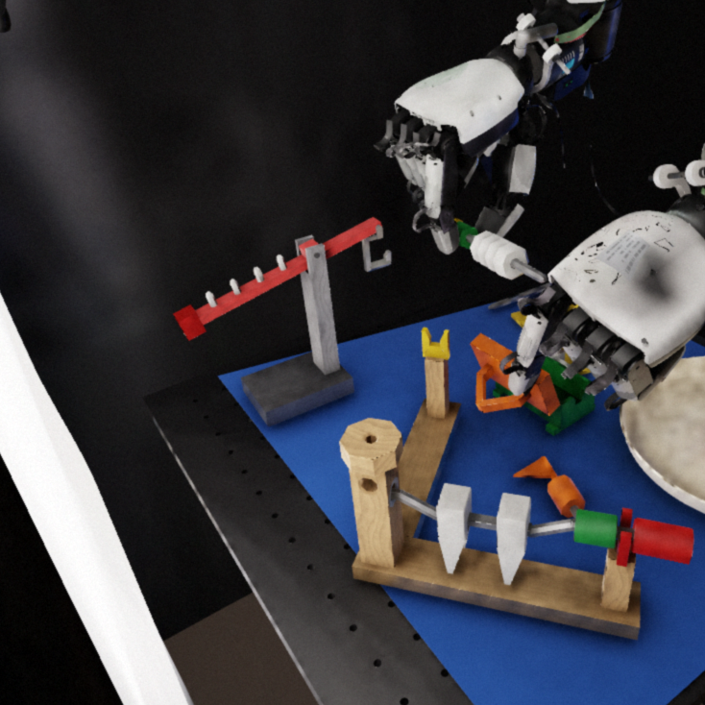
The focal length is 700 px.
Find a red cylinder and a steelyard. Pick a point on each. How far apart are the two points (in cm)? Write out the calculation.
Red cylinder: at (672, 549), depth ≈ 39.6 cm
Steelyard: at (308, 371), depth ≈ 66.4 cm
Difference in the image plane ≈ 26.1 cm
Depth difference = 66.4 - 39.6 = 26.8 cm
Straight-line distance = sqrt(difference in the image plane^2 + depth difference^2) = sqrt(26.1^2 + 26.8^2) = 37.4 cm
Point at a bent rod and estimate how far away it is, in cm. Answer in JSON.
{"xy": [601, 536], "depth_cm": 40.6}
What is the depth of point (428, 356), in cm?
57.8
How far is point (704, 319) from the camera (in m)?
0.433
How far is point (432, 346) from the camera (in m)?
0.572
